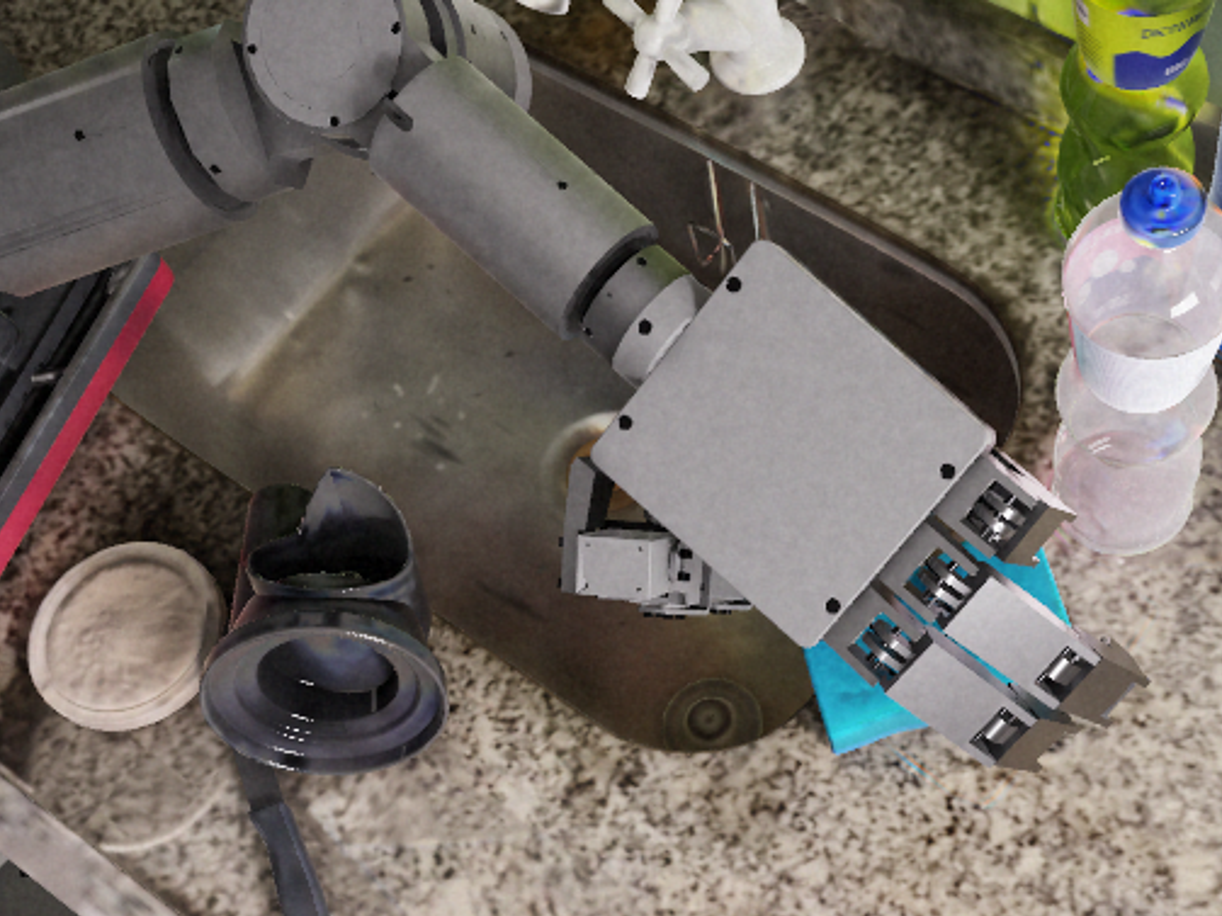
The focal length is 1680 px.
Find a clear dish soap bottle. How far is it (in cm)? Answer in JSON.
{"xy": [1133, 487], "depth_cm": 69.0}
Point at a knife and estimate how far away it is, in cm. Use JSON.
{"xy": [273, 822], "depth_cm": 72.7}
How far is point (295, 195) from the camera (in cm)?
97.6
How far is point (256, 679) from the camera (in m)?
0.704
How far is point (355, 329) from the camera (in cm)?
101.8
